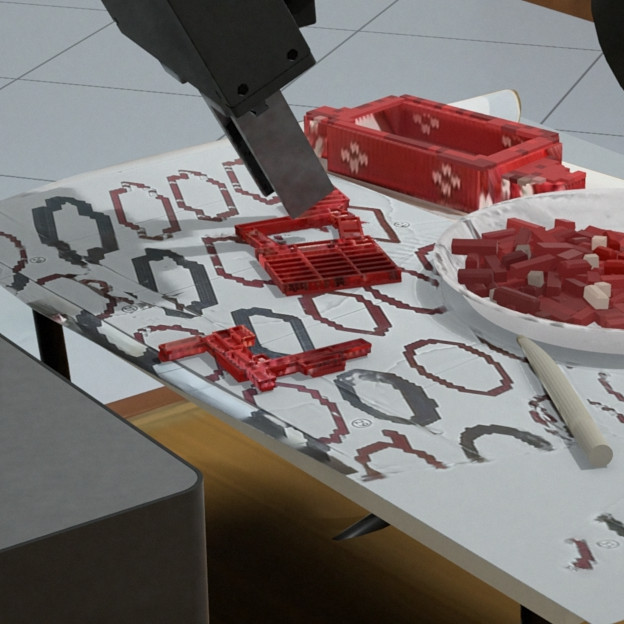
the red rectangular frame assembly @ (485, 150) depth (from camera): 113.7 centimeters
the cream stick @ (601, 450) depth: 81.6 centimeters
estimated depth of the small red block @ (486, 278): 97.1 centimeters
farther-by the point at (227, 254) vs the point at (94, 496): 38.6 centimeters
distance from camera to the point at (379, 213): 108.1 centimeters
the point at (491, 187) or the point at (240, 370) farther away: The point at (491, 187)
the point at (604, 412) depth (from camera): 86.4 centimeters
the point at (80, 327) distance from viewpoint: 95.4 centimeters
